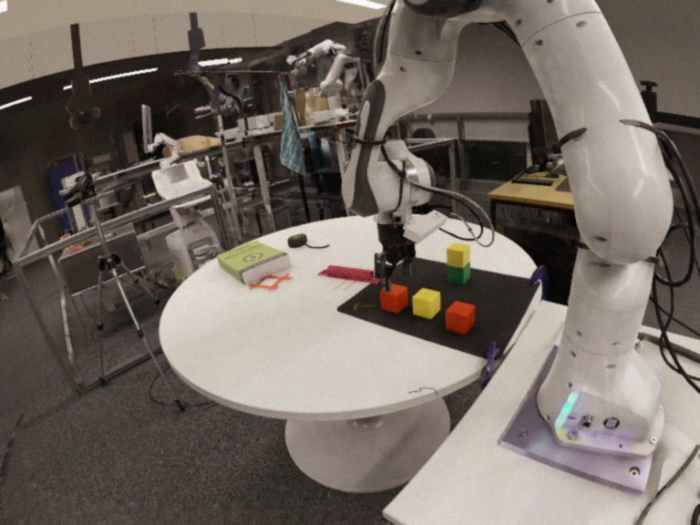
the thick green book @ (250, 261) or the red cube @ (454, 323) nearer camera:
the red cube
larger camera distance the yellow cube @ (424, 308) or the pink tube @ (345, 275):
the pink tube
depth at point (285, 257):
118.6 centimetres
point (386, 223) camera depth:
76.5 centimetres
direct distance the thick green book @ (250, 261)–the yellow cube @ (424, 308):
64.3 centimetres
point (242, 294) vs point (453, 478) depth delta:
64.7 centimetres
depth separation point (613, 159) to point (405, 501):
14.3 centimetres
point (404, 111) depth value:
52.2 centimetres
